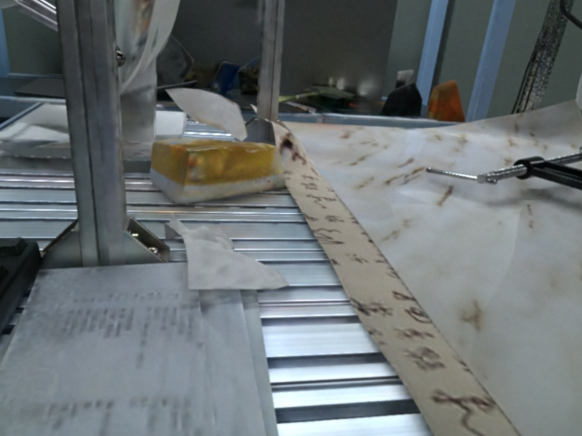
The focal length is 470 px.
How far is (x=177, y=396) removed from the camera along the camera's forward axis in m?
0.24

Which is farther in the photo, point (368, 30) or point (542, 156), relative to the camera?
point (368, 30)

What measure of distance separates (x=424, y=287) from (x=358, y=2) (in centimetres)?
173.5

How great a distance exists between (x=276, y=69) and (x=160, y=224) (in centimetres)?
36.1

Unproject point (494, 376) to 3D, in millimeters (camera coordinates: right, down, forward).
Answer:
(121, 94, 277)

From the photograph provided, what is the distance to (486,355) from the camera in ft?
0.97

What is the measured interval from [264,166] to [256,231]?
11.3cm

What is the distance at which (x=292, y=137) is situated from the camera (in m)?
0.61

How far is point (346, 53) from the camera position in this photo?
6.271ft

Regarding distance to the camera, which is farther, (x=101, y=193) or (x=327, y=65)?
(x=327, y=65)

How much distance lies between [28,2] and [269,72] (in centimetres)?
35.7

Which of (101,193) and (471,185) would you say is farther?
(471,185)

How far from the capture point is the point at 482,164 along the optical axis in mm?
724

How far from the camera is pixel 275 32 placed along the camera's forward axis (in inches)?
27.00

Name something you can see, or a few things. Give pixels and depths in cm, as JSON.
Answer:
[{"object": "beige calligraphy cloth", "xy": [439, 368], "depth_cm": 27.5}, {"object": "light grey scrap", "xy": [210, 273], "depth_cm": 32.9}, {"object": "yellow tissue pack", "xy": [228, 167], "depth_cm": 49.0}]

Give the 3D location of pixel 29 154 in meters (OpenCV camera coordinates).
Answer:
(-0.299, -0.073, 0.537)

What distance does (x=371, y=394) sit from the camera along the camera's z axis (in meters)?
0.26

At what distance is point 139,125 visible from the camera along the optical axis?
61.6cm
